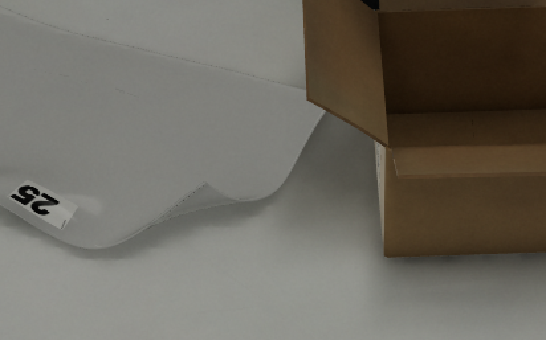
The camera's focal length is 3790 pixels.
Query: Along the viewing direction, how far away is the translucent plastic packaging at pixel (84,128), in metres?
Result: 2.59
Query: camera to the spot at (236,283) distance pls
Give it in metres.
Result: 2.49
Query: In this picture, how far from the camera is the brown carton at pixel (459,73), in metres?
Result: 2.57
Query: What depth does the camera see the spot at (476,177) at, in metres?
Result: 2.46
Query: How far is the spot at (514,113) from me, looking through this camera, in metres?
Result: 2.60
